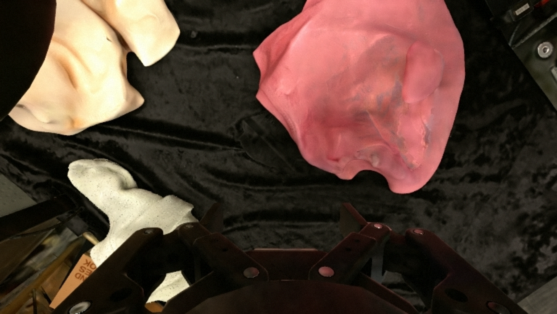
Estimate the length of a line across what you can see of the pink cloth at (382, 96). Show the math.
Real size ≈ 22.2 cm
Edges: (256, 96), (460, 96)
Size in pixels = 460 − 256 = 204 px
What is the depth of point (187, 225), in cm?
11.8
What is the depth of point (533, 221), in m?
0.319
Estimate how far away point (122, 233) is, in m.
0.265
